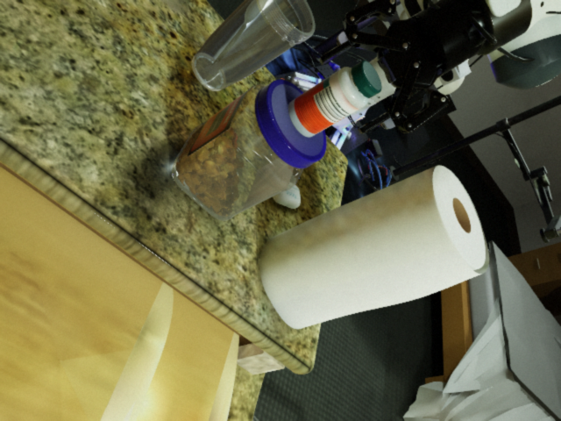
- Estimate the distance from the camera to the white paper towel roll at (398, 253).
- about 21.9 inches
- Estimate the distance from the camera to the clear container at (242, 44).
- about 26.3 inches
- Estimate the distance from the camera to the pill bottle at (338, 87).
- about 20.6 inches
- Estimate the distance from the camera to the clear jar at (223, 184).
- about 23.6 inches
